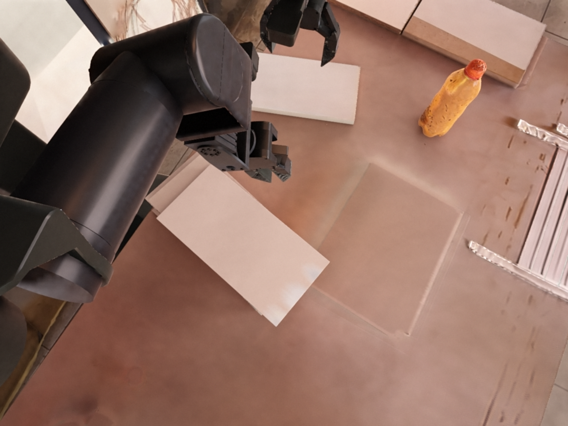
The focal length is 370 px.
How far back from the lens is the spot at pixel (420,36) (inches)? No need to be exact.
~35 in
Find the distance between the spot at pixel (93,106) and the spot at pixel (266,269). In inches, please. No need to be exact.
~17 in
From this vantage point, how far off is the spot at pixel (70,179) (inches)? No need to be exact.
~9 in
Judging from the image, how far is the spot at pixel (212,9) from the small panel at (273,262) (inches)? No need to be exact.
~77 in
